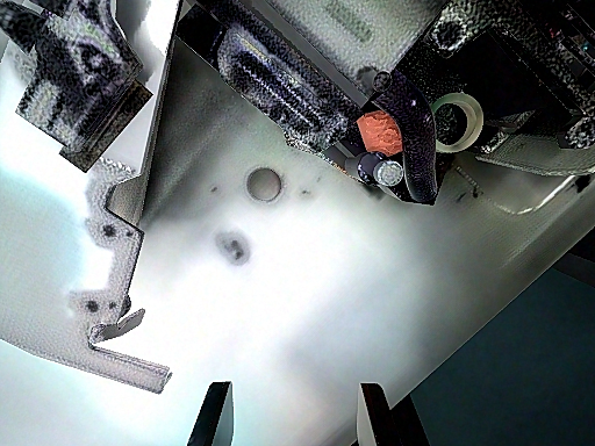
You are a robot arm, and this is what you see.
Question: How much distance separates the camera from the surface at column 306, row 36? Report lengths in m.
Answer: I'd estimate 0.120 m.

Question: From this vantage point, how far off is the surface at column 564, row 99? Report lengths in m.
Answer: That's 0.123 m.

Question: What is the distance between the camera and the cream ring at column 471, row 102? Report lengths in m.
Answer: Roughly 0.166 m from the viewpoint.

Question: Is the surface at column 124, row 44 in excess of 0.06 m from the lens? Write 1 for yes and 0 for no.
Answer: 1

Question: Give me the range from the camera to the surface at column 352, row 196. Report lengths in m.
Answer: Estimated at 0.242 m.

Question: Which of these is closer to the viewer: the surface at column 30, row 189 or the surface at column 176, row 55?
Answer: Should be the surface at column 30, row 189.

